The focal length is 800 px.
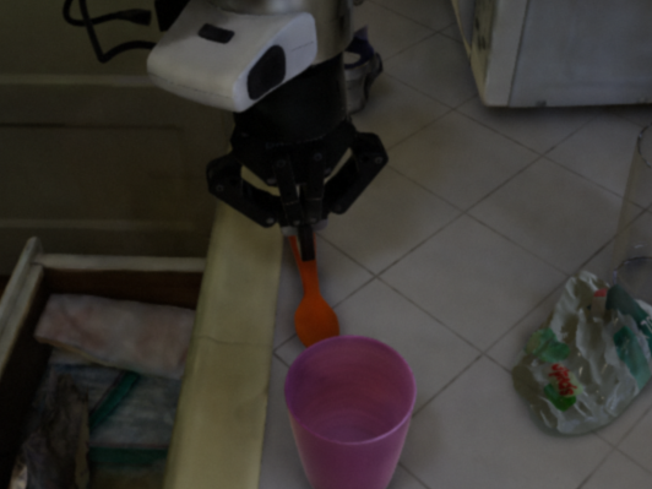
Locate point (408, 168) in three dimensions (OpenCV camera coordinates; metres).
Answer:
(0.076, -0.070, 0.736)

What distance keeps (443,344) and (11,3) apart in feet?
3.852

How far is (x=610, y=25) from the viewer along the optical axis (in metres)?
0.722

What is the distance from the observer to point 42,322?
2.585ft

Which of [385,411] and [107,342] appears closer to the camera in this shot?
[385,411]

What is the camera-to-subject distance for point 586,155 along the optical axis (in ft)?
2.452

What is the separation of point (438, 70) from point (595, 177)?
8.73 inches

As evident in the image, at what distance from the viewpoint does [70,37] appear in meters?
1.466

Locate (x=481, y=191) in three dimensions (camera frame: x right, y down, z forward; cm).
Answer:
(13.8, -4.7, 71.1)

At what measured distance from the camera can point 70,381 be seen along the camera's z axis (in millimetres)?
777

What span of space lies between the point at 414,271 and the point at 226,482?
22.8cm

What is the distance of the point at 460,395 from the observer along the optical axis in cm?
55.4

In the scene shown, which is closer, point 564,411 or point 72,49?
point 564,411

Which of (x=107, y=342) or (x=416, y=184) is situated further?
(x=107, y=342)

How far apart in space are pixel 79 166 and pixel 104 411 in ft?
3.278

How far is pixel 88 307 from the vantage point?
2.710ft

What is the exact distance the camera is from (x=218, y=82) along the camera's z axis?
16.28 inches
